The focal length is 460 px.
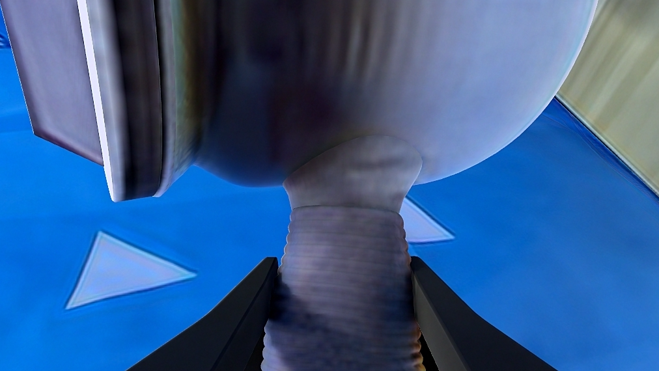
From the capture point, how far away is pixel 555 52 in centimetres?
10.0

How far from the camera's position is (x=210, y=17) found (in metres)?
0.077

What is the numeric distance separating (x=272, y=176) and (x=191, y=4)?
0.044 m

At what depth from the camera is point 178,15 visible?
7.1 cm

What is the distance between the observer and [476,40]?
89mm

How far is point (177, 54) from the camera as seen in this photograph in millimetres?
73

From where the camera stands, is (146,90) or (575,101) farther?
(575,101)

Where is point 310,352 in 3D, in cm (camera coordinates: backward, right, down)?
(-9.1, -0.4, 3.3)

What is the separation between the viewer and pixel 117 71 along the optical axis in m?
0.067

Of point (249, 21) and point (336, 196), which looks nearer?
point (249, 21)

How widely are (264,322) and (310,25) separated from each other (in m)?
0.060

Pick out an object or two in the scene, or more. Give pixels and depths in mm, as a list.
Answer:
- teapot lid [117, 112]: 71 mm

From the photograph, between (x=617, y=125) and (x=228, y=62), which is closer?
(x=228, y=62)

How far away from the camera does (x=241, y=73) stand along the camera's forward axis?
8.3cm

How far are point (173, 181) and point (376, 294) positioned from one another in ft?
0.164

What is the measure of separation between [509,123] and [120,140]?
85 millimetres

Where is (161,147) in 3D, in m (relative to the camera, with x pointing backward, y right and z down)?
(-0.080, -0.029, -0.007)

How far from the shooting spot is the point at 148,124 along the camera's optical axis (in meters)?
0.075
